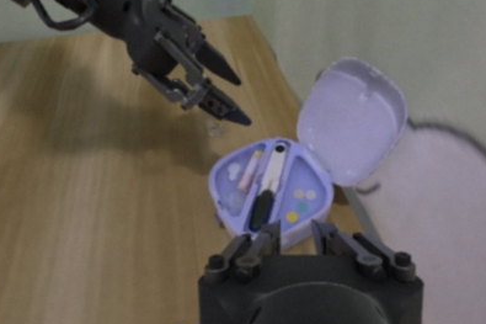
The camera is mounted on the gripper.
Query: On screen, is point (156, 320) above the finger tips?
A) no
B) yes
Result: A)
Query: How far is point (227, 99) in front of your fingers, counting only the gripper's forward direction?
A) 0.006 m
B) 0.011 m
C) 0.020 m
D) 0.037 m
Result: D)
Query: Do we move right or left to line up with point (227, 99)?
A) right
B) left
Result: B)
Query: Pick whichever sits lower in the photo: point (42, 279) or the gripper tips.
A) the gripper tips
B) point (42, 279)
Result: B)
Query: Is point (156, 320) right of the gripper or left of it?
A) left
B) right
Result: A)
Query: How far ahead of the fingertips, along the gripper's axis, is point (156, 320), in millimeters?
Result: 7 mm
